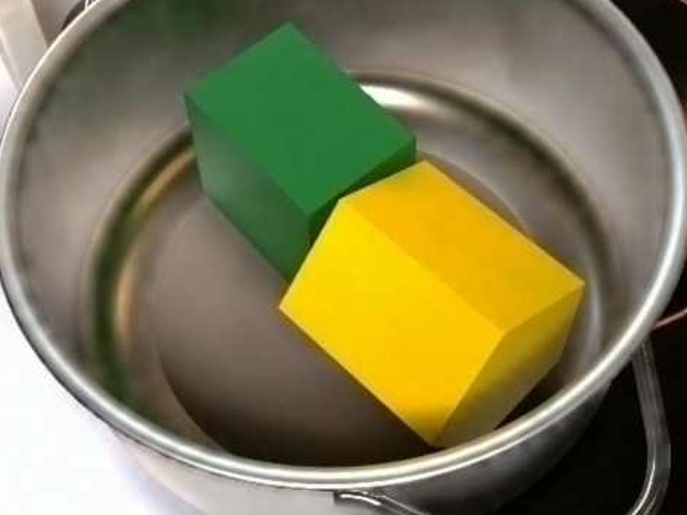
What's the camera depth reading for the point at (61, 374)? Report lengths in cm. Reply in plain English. Along the camera's viewing axis, the point at (61, 374) is 20.0cm out.
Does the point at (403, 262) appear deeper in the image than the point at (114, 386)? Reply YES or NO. NO.
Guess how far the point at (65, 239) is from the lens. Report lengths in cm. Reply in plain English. In camera coordinates, the point at (65, 239) has a depth of 25.0cm.
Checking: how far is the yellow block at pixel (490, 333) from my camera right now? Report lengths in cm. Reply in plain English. Measured from the camera, the yellow block at pixel (490, 333) is 21.2cm away.
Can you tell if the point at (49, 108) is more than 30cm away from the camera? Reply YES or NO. NO.
